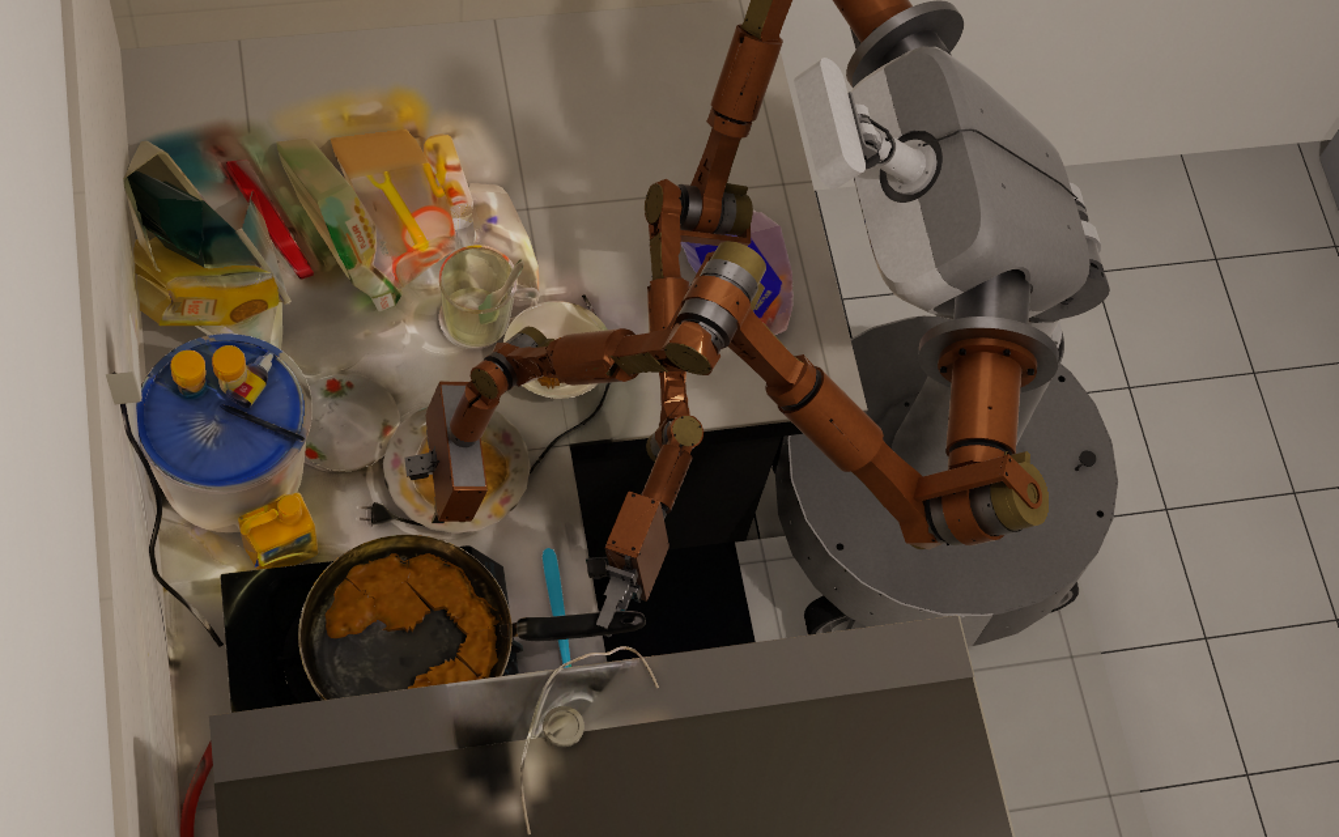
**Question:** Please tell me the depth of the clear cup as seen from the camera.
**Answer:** approx. 2.97 m

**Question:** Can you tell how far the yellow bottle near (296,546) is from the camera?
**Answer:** approx. 2.80 m

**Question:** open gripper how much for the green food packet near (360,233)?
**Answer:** approx. 0.08 m

